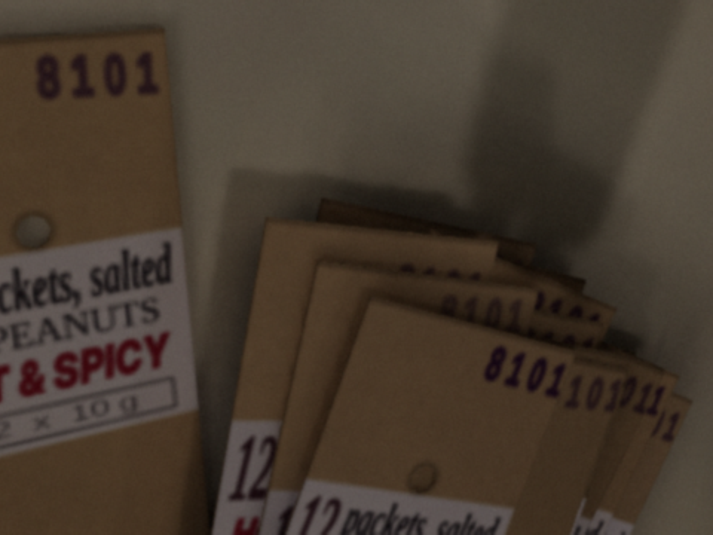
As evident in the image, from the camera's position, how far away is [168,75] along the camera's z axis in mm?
161

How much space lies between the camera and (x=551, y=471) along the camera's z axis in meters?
0.194

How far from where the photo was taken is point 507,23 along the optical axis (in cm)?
18.8

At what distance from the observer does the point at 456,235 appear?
0.183 m

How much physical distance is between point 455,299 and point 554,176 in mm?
38

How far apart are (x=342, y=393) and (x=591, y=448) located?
0.181 ft

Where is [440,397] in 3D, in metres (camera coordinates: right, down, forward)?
(0.014, 0.022, 0.178)

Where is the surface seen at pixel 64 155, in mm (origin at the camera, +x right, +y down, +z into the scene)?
(-43, -17, 157)

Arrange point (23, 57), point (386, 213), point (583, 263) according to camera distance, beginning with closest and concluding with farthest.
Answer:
point (23, 57) → point (386, 213) → point (583, 263)

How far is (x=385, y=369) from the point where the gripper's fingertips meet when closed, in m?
0.098

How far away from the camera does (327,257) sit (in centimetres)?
16.7

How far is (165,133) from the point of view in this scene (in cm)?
16.3

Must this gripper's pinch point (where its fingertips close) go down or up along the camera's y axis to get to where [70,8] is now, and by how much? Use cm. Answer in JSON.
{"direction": "up", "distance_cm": 3.6}

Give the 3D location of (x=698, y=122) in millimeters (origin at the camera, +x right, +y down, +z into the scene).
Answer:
(68, -29, 213)

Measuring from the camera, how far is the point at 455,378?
0.178 metres

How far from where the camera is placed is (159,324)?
0.558 ft

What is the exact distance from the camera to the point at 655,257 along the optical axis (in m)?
0.216

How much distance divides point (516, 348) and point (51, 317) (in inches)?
3.02

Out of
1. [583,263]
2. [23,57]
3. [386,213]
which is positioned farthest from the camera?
[583,263]

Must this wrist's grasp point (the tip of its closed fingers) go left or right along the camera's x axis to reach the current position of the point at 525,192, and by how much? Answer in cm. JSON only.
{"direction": "right", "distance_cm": 3.0}

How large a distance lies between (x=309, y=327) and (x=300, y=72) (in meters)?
0.041

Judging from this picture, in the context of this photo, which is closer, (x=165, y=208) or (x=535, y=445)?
(x=165, y=208)

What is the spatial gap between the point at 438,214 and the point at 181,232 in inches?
1.89

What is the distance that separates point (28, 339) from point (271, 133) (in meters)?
0.050

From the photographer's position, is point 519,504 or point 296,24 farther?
point 519,504

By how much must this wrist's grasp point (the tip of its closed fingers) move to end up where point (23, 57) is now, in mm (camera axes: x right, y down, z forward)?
(-48, -29, 76)
